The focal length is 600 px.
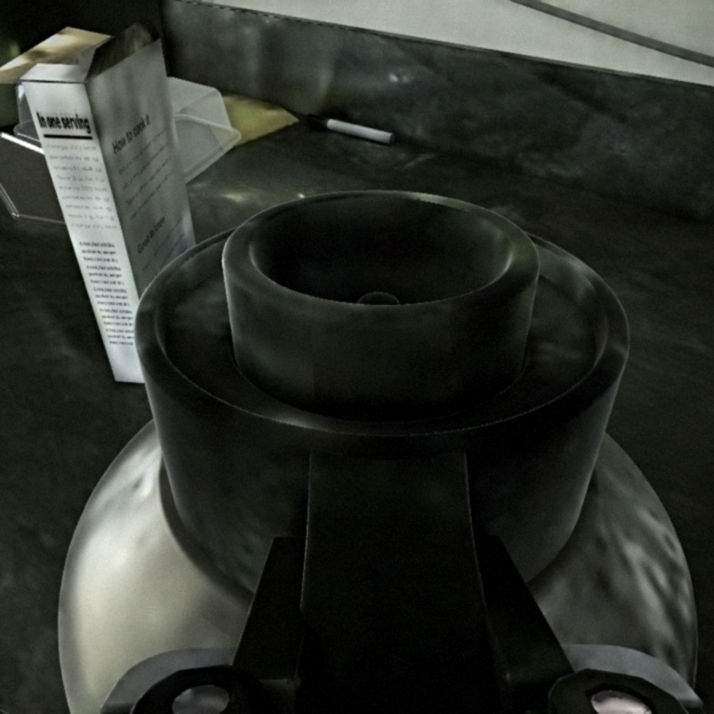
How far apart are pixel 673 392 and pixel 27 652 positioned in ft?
1.156

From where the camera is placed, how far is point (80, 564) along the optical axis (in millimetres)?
139

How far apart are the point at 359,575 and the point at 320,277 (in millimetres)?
77

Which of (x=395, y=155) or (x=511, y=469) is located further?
(x=395, y=155)

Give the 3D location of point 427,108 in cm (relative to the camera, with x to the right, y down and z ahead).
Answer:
(7.6, -26.9, 65.1)

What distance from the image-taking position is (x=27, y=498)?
0.957 ft

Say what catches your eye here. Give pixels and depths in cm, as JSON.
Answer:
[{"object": "white cardboard box", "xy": [111, 212], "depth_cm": 28.9}, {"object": "marker pen", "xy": [310, 119], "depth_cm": 72.3}]

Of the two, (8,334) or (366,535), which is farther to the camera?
(8,334)

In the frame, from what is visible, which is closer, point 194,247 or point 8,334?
point 194,247

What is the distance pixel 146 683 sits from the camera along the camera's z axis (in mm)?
62

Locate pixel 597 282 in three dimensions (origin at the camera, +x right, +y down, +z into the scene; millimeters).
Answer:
(51, -16, 127)

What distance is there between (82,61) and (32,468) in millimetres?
206

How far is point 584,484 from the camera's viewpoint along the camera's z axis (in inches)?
4.50

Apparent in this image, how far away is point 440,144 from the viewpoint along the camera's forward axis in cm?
66.3

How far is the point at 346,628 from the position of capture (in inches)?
2.72

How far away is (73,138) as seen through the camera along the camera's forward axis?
268 millimetres

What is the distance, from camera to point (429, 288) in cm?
13.5

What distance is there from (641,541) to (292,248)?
104mm
